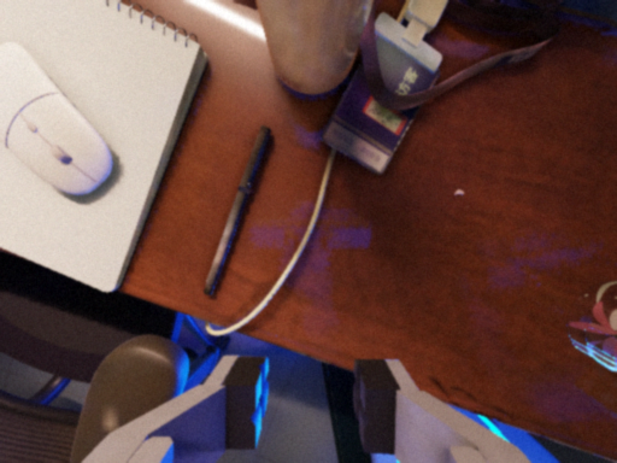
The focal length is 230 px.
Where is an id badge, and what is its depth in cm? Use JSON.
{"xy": [363, 139], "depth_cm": 18.6}
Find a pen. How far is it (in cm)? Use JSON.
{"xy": [264, 135], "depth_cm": 18.2}
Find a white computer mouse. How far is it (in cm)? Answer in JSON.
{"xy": [39, 130], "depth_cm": 16.1}
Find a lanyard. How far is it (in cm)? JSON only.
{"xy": [499, 17], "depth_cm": 16.7}
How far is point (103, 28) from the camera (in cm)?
16.8
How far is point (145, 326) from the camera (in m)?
0.521
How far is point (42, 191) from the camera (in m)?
0.188
